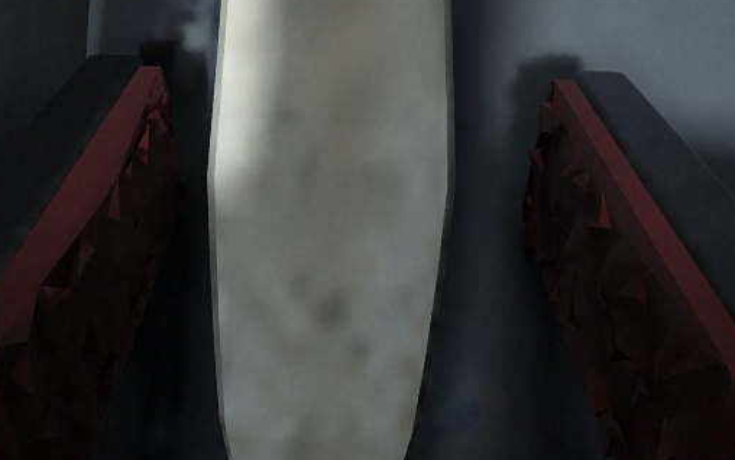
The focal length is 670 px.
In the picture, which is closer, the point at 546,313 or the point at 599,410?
the point at 599,410

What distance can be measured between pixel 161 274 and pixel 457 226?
0.037 m

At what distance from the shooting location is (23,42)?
6.7 centimetres

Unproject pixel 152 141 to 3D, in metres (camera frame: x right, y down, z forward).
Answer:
(-0.020, -0.008, 0.061)

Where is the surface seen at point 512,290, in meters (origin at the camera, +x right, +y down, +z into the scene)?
(0.018, 0.008, 0.083)

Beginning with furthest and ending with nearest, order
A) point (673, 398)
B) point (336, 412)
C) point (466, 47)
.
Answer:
1. point (466, 47)
2. point (336, 412)
3. point (673, 398)

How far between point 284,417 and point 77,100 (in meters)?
0.033

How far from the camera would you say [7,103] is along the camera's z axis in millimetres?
65

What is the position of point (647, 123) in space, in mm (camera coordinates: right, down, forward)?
(24, -9, 58)

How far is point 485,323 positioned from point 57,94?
0.178 ft

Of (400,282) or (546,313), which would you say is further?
(546,313)

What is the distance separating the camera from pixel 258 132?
0.193 feet

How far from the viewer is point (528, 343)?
0.274ft

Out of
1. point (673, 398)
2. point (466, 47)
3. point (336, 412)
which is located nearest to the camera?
point (673, 398)

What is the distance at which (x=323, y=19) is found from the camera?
0.059 meters

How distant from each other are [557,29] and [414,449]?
55 mm

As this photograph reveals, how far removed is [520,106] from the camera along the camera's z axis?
3.27 inches

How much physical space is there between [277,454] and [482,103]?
0.158 feet

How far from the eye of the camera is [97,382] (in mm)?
49

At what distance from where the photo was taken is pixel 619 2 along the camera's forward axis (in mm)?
84

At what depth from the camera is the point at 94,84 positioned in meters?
0.059
